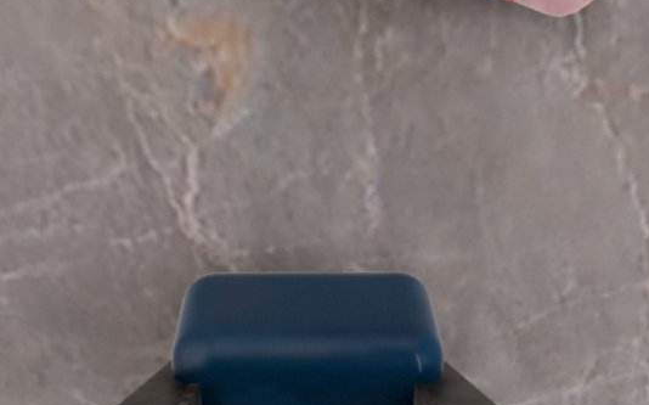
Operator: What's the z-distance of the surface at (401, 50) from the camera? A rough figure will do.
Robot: 0.14 m
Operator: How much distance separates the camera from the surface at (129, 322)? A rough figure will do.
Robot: 0.17 m
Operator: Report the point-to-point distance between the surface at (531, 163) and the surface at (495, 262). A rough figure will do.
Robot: 0.02 m
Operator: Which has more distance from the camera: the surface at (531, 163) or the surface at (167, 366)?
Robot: the surface at (531, 163)
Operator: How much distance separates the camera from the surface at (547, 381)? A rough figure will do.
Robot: 0.17 m
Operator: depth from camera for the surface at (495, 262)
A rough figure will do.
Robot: 0.16 m
